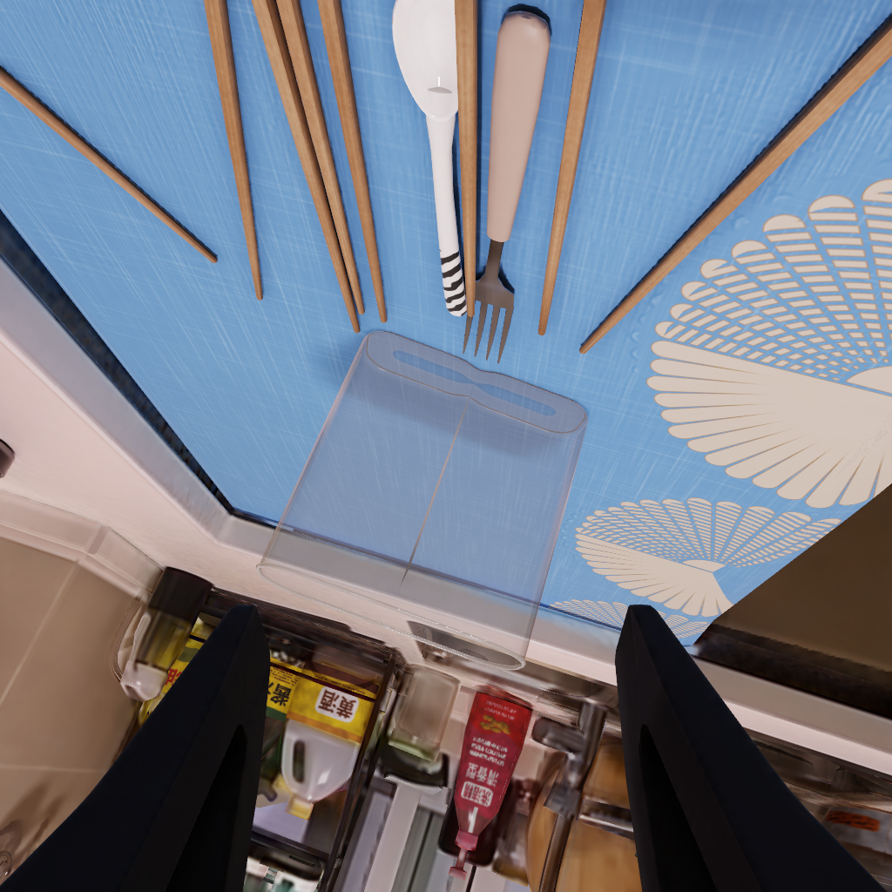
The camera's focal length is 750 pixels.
Right now, pixel (624, 18) is 19.8 centimetres from the gripper tips.
Compared with the fingertips, the fork at (512, 99) sits off to the side by 2.3 centimetres to the right.
In the pointing direction, the distance still to close between the jaws and the brown wooden chopstick at (581, 68) is 18.9 centimetres.
Moving straight along its axis, the tool tip reaches the level of the fork at (512, 99) after 19.9 centimetres.
The approach depth from the fingertips to the clear utensil holder at (462, 572) is about 16.7 centimetres.
Projected onto the approach axis, the distance from the fingertips to pixel (587, 23) comes to 18.4 centimetres.
The horizontal offset in the image from the tool tip to the brown wooden chopstick at (581, 68) is 4.3 centimetres to the right.
